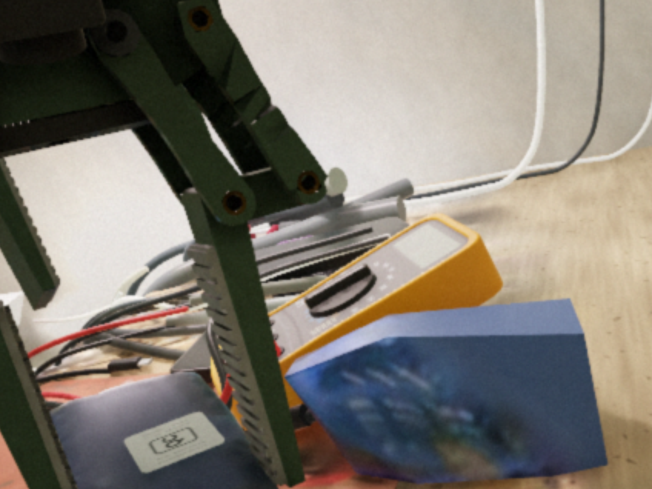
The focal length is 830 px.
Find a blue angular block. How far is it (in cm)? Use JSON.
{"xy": [385, 397], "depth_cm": 35.1}
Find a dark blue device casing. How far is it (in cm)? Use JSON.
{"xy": [123, 452], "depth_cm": 25.0}
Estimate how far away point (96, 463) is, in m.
0.25
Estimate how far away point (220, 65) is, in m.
0.20
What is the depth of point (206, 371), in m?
0.48
